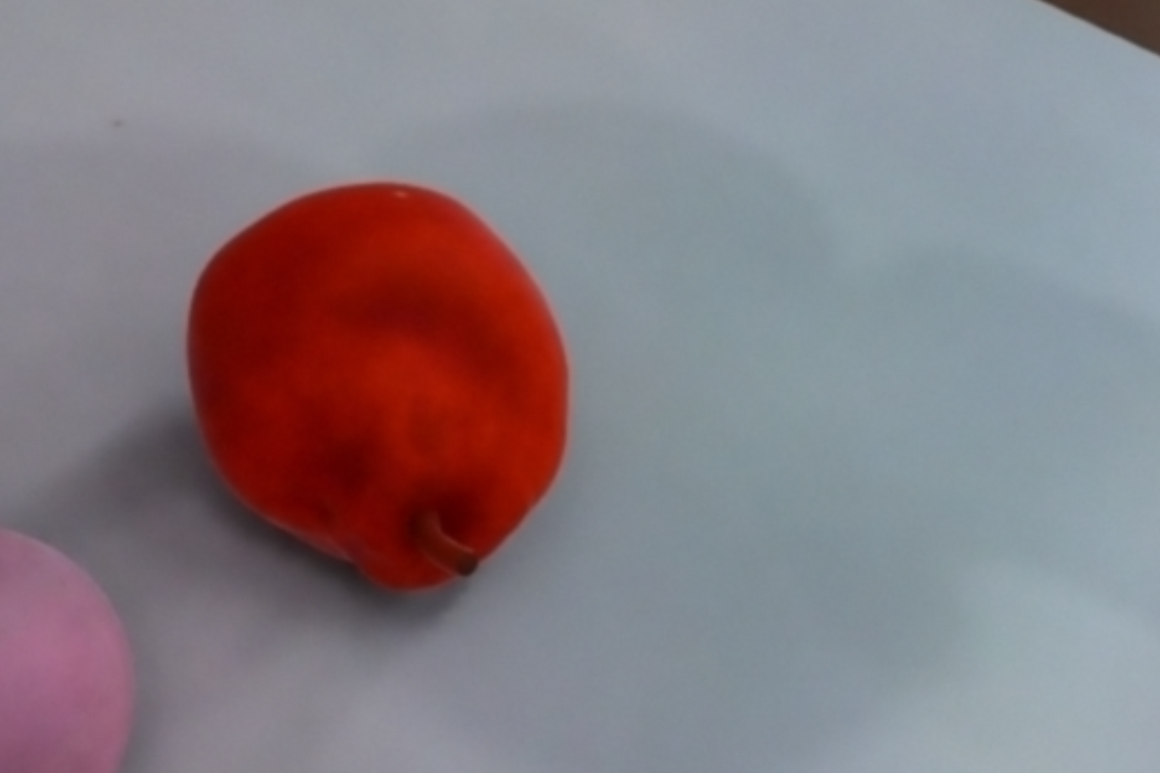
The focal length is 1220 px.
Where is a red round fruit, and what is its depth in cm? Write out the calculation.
Location: (437, 333)
Edge pixels: (235, 235), (522, 521)
Span in pixels = sqrt((522 - 235)^2 + (521 - 235)^2) = 405 px
True span ≈ 8.4 cm
Distance = focal length * true span / span in pixels = 1220 * 8.4 / 405 = 25.3 cm
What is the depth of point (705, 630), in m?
0.290
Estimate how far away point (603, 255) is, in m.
0.375
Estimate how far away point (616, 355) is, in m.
0.346
